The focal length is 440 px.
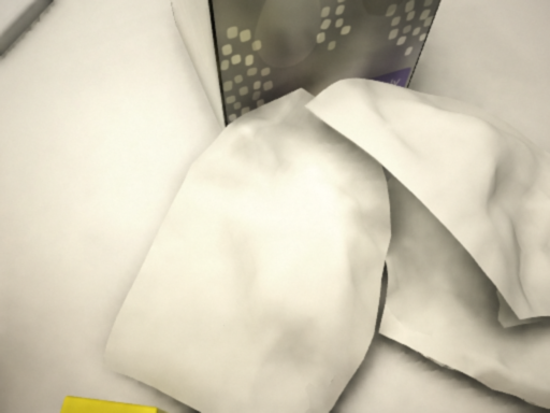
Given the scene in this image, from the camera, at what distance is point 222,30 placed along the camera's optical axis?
0.591ft

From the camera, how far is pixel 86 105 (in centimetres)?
26.4

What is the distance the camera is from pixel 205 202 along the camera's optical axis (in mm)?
214

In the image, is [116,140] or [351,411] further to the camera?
[116,140]

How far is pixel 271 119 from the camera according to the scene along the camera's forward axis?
0.216 metres

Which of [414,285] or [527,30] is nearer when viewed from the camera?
[414,285]

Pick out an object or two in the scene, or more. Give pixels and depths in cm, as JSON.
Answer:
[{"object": "crumpled paper towel", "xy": [250, 253], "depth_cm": 19.5}]

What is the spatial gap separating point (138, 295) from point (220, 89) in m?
0.102

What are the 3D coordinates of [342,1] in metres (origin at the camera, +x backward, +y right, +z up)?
(-0.191, 0.029, 0.089)

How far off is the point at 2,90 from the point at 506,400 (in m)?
0.317

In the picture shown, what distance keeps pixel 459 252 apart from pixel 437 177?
0.191 feet

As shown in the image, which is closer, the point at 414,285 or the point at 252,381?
the point at 252,381

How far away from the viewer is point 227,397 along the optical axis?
0.172 meters

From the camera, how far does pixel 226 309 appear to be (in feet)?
0.626

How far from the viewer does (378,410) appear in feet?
0.609

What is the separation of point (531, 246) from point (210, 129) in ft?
0.569

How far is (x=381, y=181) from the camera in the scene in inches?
7.99

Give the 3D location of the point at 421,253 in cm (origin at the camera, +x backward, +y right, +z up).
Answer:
(-21.7, 7.2, -2.3)
